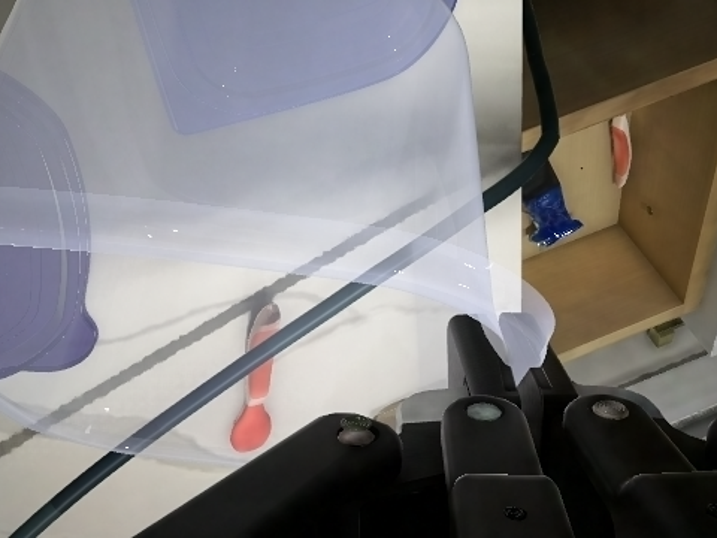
The spot at (586,256) or the spot at (330,428), which one's closer? Tell me briefly. The spot at (330,428), I think.
For the slim red utensil at (619,126) and the spot at (586,27), whose distance to the camera is larger? Answer in a sentence. It's the slim red utensil at (619,126).
How far is the spot at (45,475) from me, looking through this camera in m? Answer in a sentence. The camera is 0.457 meters from the spot at (45,475).
How far is the spot at (705,462) from where the picture was taken in m? Answer in a sentence. It's 0.119 meters away.
